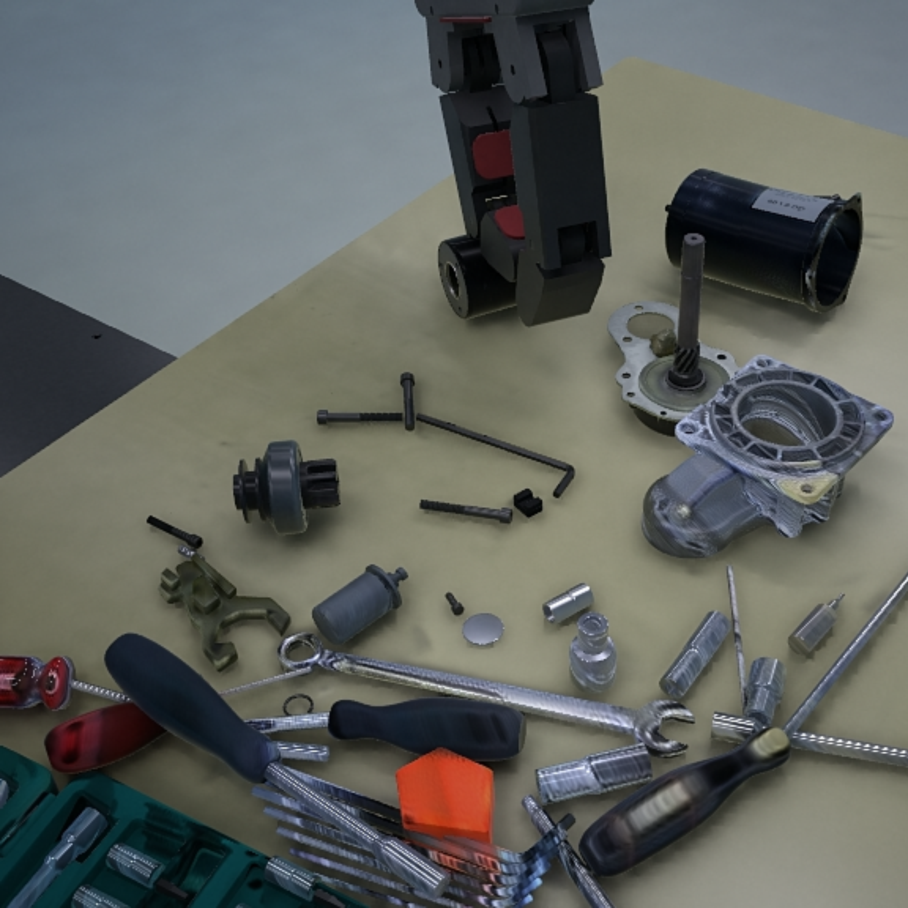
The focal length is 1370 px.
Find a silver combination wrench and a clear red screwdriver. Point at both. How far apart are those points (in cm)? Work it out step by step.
Silver combination wrench: at (643, 732), depth ≈ 63.4 cm
Clear red screwdriver: at (54, 688), depth ≈ 63.0 cm
Gap across the image ≈ 27.1 cm
Depth gap = 63.4 - 63.0 = 0.4 cm
Total distance = sqrt(gap across the image^2 + depth gap^2) = sqrt(27.1^2 + 0.4^2) = 27.1 cm
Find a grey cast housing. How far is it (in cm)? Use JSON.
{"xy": [790, 476], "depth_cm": 70.6}
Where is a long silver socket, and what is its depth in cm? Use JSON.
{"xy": [694, 662], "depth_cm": 65.7}
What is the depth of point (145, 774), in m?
0.620
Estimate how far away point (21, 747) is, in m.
0.631
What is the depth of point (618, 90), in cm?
113.5
